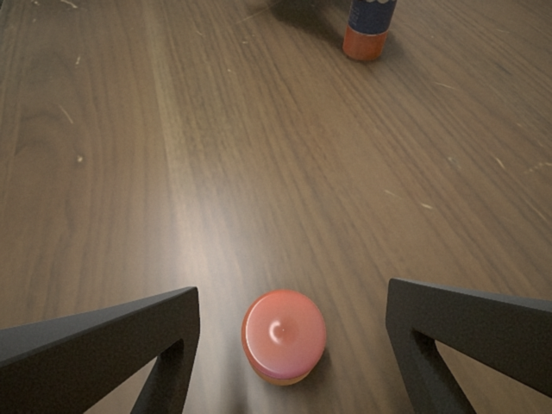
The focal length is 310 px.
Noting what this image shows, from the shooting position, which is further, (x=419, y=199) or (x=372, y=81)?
(x=372, y=81)

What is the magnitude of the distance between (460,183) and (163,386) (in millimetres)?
157

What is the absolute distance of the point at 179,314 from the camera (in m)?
0.068

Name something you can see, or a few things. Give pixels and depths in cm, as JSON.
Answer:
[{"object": "orange glue stick", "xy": [362, 40], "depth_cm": 20.0}, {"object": "orange cylinder", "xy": [287, 331], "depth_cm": 9.7}]

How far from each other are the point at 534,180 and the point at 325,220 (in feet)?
0.364

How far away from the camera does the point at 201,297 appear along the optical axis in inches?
5.01

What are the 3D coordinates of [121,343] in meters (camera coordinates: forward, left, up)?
(0.045, 0.022, -0.020)

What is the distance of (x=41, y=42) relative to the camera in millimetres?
223

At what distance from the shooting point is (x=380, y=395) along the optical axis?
0.359ft

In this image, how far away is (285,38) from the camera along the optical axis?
0.746ft

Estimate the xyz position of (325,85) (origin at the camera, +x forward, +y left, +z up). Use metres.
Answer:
(0.199, -0.032, 0.077)

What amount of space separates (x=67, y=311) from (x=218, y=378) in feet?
0.217

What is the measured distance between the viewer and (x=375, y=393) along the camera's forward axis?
0.110m

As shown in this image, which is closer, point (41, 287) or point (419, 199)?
point (41, 287)

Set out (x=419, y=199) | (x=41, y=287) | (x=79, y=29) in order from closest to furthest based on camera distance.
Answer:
(x=41, y=287), (x=419, y=199), (x=79, y=29)

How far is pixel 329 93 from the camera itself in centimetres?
19.5

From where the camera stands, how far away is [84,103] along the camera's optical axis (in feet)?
0.621

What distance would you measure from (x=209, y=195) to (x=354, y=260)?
75 millimetres
